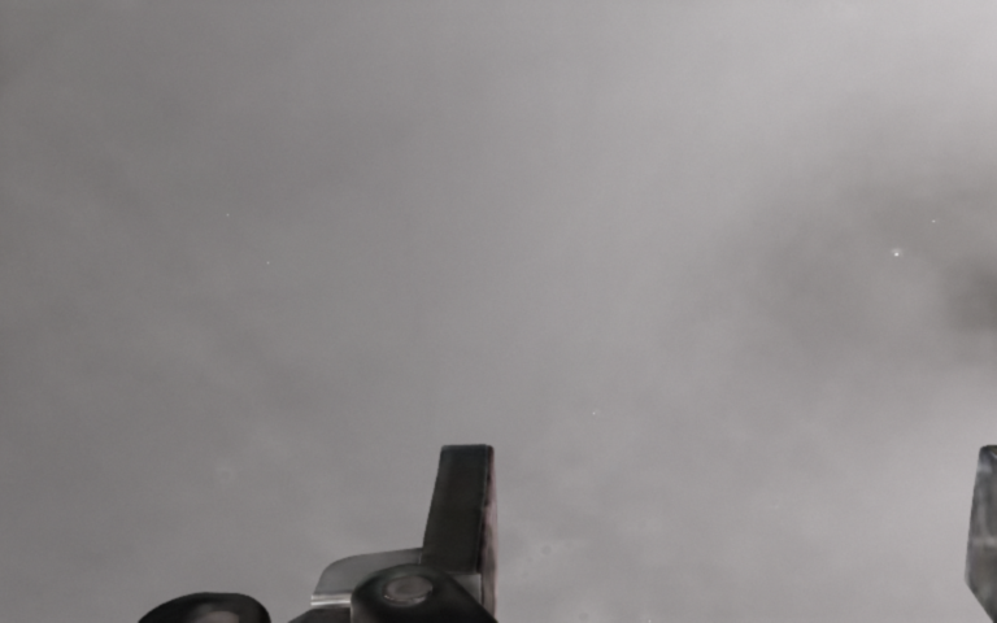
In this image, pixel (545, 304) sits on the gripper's left.
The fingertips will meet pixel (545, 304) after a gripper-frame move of 2.2 cm to the left, 1.9 cm down and 15.6 cm forward.
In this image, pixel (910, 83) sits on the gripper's right.
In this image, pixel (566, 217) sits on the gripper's left.
